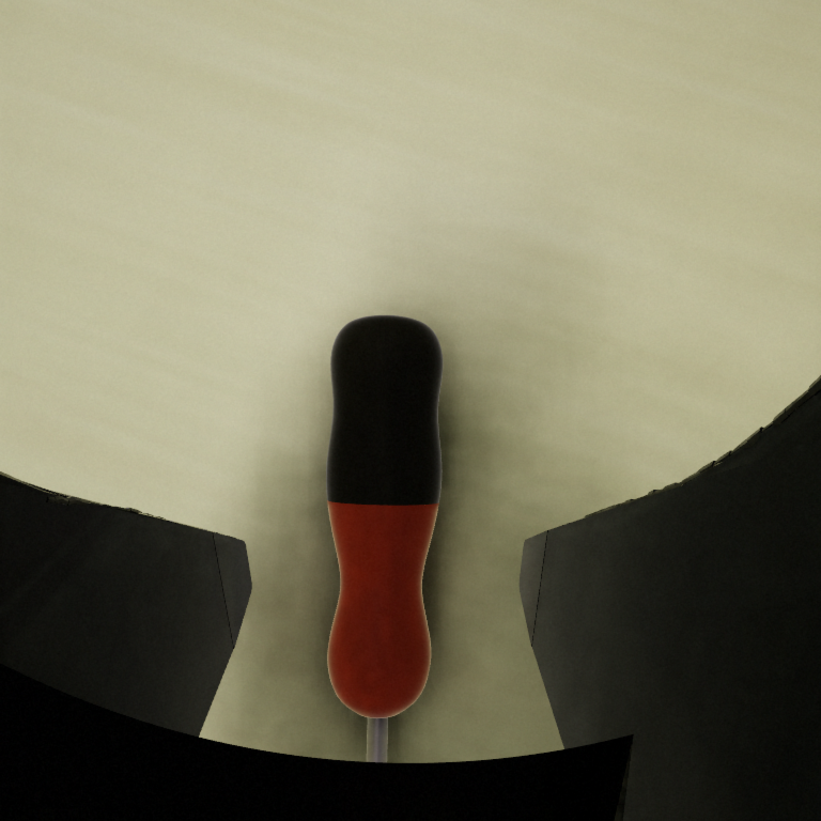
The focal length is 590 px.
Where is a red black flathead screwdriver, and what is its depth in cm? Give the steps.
Location: (402, 453)
Edge pixels: (333, 538), (430, 539)
Apparent size = √((430 - 333)² + (539 - 538)²) = 97 px
Real size ≈ 2.4 cm
Distance = focal length × real size / apparent size = 590 × 2.4 / 97 = 14.6 cm
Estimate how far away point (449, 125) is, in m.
0.18
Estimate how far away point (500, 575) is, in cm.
16.5
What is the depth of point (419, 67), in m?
0.19
